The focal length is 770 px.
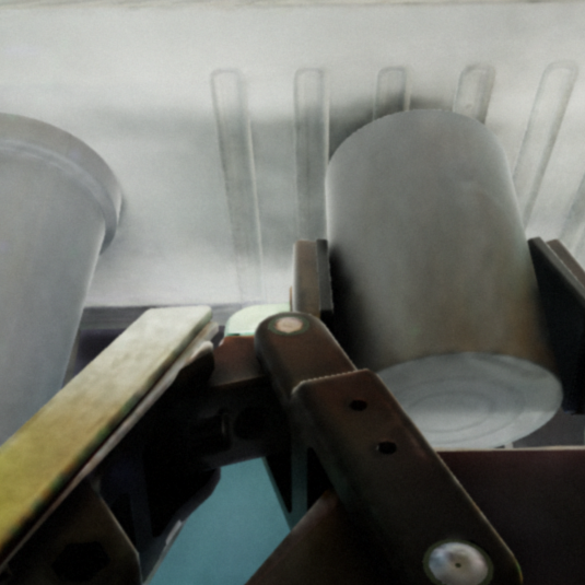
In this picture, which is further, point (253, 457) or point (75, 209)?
point (75, 209)

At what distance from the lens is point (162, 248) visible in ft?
0.70

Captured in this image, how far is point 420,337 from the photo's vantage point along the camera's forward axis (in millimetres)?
131

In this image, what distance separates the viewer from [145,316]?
0.395ft

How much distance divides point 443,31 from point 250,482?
0.11 m

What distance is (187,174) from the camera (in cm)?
19.1

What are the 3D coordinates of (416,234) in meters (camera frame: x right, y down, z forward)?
(0.023, -0.011, 0.144)

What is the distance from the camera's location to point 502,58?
16.3 centimetres

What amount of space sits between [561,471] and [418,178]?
0.239 ft

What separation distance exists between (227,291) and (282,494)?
117 millimetres

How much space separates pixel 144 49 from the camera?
16.1 centimetres

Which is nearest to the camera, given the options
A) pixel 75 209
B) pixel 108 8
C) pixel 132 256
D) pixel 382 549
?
pixel 382 549

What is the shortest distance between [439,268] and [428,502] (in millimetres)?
64

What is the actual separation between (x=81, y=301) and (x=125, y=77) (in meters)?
0.05

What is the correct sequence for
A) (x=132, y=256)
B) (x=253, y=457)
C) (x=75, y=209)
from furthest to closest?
(x=132, y=256), (x=75, y=209), (x=253, y=457)

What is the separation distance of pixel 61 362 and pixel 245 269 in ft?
0.24

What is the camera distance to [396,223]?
147 mm

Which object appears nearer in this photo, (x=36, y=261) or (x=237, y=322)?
(x=237, y=322)

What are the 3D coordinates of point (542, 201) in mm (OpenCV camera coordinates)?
(66, -24, 201)

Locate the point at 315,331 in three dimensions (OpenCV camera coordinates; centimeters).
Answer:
(0.4, 0.6, 12.2)

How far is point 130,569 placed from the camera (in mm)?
80

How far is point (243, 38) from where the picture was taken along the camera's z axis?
159 mm

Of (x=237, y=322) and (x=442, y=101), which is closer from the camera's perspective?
(x=237, y=322)
